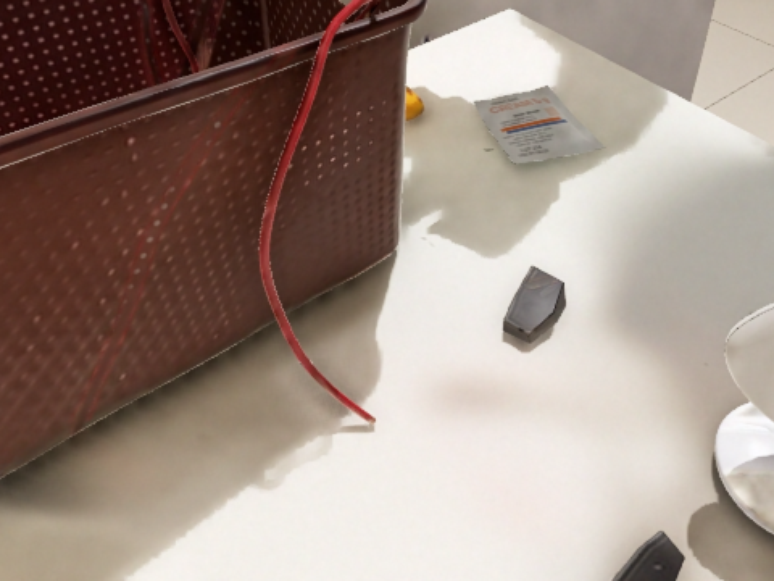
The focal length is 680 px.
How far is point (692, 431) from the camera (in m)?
0.296
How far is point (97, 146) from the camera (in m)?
0.214
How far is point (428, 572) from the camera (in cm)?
25.9
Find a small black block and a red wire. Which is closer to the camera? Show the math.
Small black block: pixel (539, 294), depth ≈ 33.8 cm
Red wire: pixel (274, 192), depth ≈ 25.4 cm
Compare the depths: 25.4 < 33.8
Closer to the camera: red wire
